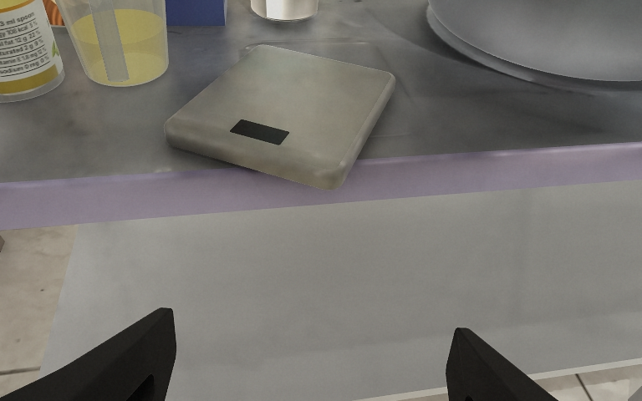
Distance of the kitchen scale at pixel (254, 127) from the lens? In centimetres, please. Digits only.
35.6

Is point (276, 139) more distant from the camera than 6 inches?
yes

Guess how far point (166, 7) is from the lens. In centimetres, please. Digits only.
50.6

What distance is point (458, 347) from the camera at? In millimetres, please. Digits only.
107

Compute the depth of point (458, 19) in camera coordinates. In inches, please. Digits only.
19.2

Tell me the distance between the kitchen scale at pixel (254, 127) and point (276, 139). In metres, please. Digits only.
0.022

